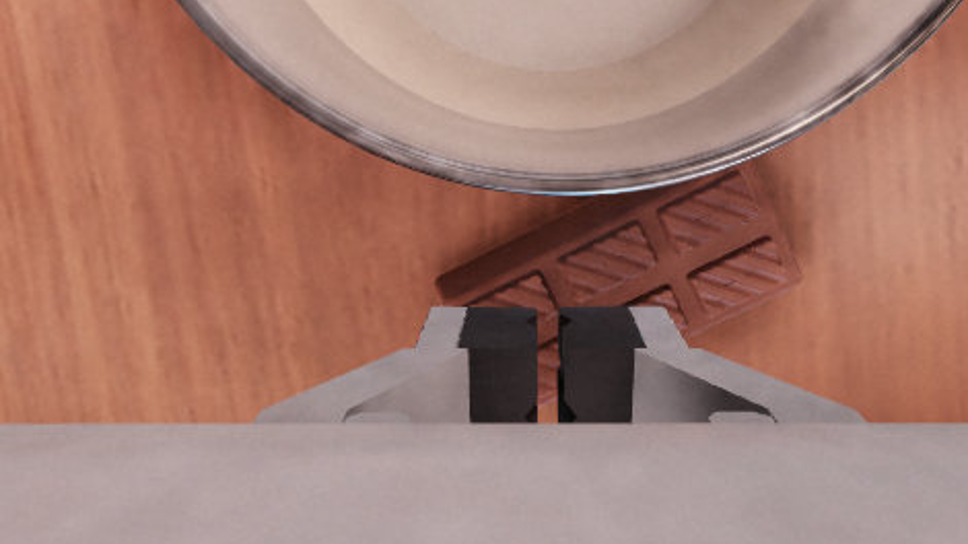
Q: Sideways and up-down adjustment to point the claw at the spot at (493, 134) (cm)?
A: Left 1 centimeter, up 3 centimeters.
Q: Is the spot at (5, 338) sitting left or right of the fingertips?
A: Left.
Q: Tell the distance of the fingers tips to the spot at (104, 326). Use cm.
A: 10 centimeters.
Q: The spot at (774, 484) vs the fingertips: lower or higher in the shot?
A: The spot at (774, 484) is lower in the shot.
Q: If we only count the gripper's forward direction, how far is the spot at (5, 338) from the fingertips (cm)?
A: 4 centimeters.
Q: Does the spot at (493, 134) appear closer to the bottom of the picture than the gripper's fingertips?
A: No.
